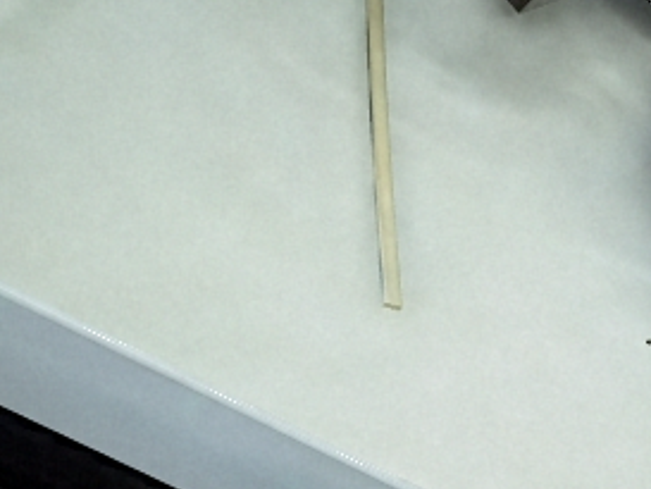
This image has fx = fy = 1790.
<question>How far off is point (82, 113) from whoever took this picture?</question>
<answer>Point (82, 113) sits about 443 mm away.</answer>
<question>For my depth test, please say which of point (270, 406) and point (625, 161) is the farther object.</question>
<answer>Point (625, 161) is the farther one.</answer>
<question>The wooden stir stick located at (377, 115) is how far from the camera?</question>
<answer>I'd say 492 mm.</answer>
<question>Okay, point (44, 447) versus point (554, 20): which one's closer to the camera?</question>
<answer>Should be point (44, 447).</answer>
<question>Please compute the straight-line distance between point (494, 149) and the wooden stir stick located at (377, 115).</question>
<answer>About 41 mm, straight-line.</answer>
